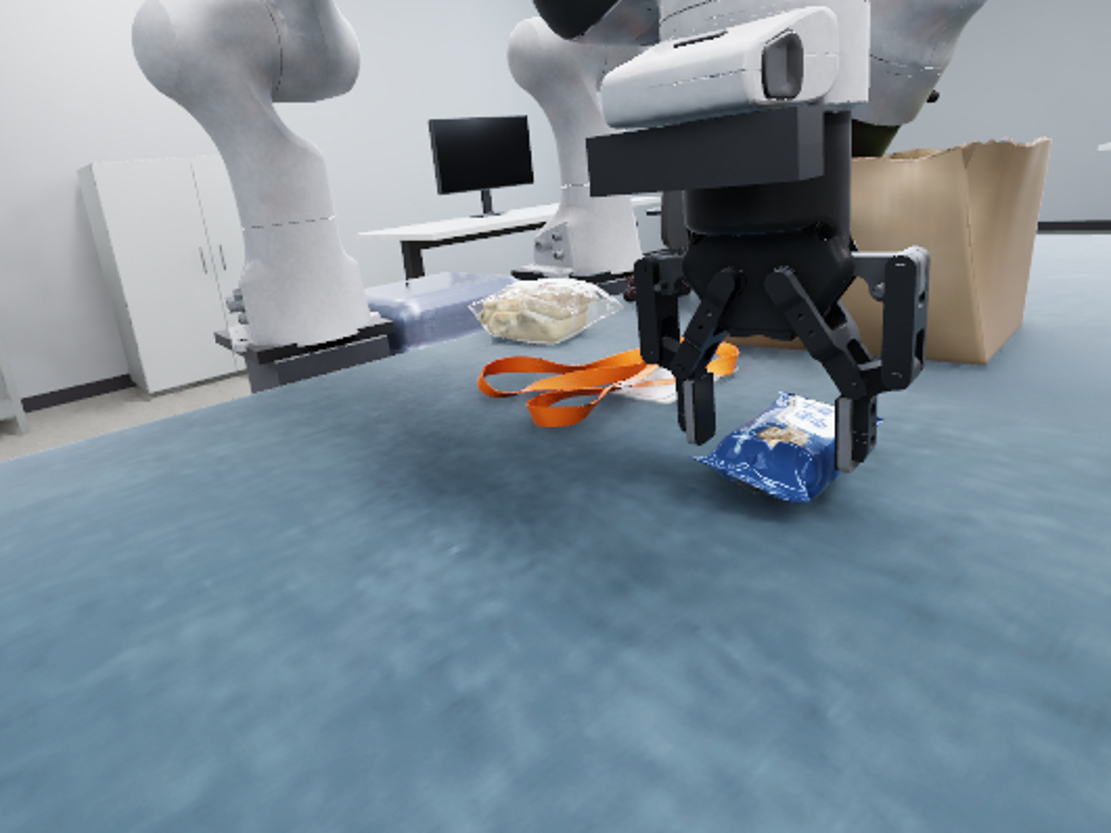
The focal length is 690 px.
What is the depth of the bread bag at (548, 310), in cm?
74.7
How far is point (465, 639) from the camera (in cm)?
27.2
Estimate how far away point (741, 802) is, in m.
0.191
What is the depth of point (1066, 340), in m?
0.552
